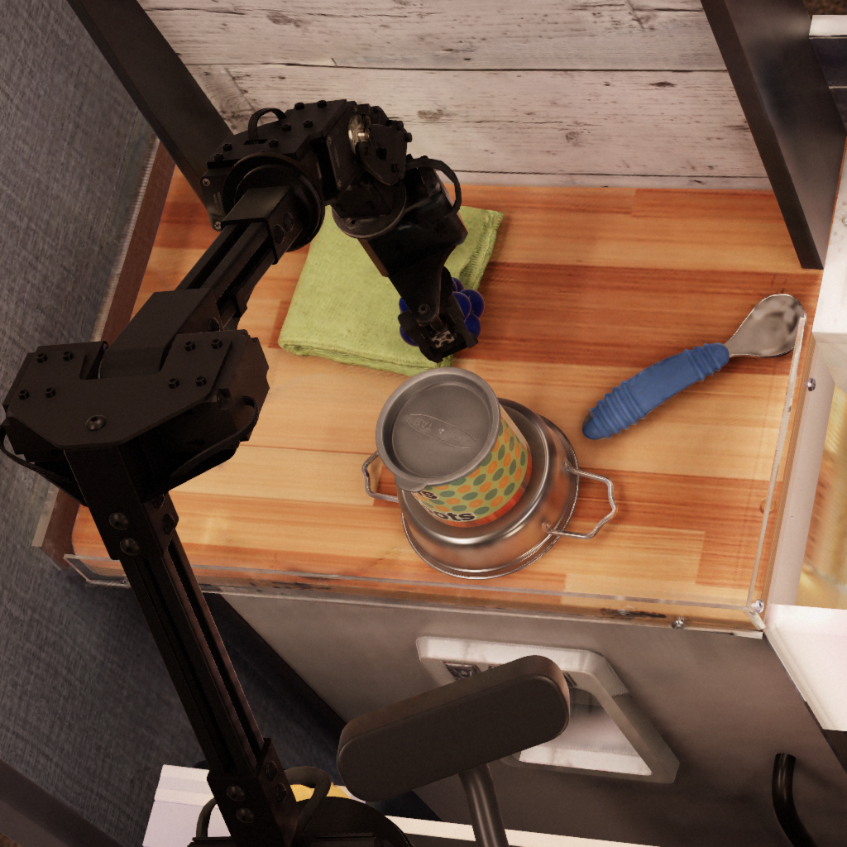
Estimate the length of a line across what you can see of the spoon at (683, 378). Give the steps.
Real size ≈ 13.0 cm
Edge pixels: (586, 436), (804, 309)
Apparent size = √((804 − 586)² + (436 − 309)²) = 252 px
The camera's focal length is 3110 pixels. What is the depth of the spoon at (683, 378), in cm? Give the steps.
Distance from the camera = focal length × real size / apparent size = 3110 × 13.0 / 252 = 160.4 cm
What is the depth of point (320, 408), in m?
1.684
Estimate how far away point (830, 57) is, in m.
1.584
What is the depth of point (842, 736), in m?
1.727
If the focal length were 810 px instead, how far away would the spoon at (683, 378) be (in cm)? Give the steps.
Distance from the camera = focal length × real size / apparent size = 810 × 13.0 / 252 = 41.8 cm
